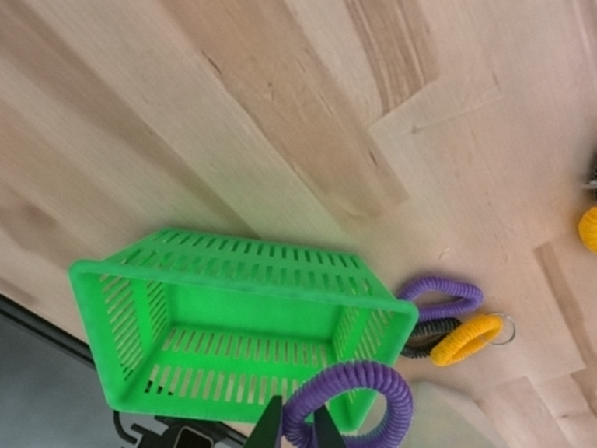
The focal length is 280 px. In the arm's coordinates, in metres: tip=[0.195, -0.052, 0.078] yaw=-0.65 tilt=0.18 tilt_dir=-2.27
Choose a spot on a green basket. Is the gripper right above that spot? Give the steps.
Green basket: pixel (279, 298)
Spot straight below the gripper: (299, 269)
Gap right in the image ≈ -0.014 m
Gap up in the image ≈ -0.026 m
Image right, in the arm's axes = (cos(yaw), sin(yaw)) = (cos(-0.65), sin(-0.65)) = (0.796, -0.605)
Image up, in the arm's axes = (-sin(yaw), cos(yaw)) = (0.605, 0.796)
Move = gap right × image right + gap up × image up = -0.014 × (0.796, -0.605) + (-0.026) × (0.605, 0.796) = (-0.027, -0.012) m
New position = tip + move = (0.195, -0.052) + (-0.027, -0.012) = (0.168, -0.064) m
Distance to move = √((-0.027)² + (-0.012)²) = 0.030 m
Lined up (within 0.02 m)? 0.030 ≥ 0.02, so no
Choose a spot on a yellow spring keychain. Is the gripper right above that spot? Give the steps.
Yellow spring keychain: pixel (446, 355)
Spot straight below the gripper: (299, 269)
Gap right in the image ≈ 0.102 m
Gap up in the image ≈ -0.057 m
Image right, in the arm's axes = (cos(yaw), sin(yaw)) = (cos(-0.65), sin(-0.65)) = (0.796, -0.605)
Image up, in the arm's axes = (-sin(yaw), cos(yaw)) = (0.605, 0.796)
Move = gap right × image right + gap up × image up = 0.102 × (0.796, -0.605) + (-0.057) × (0.605, 0.796) = (0.047, -0.107) m
New position = tip + move = (0.195, -0.052) + (0.047, -0.107) = (0.242, -0.159) m
Distance to move = √(0.047² + (-0.107)²) = 0.117 m
Lined up (within 0.02 m)? 0.117 ≥ 0.02, so no
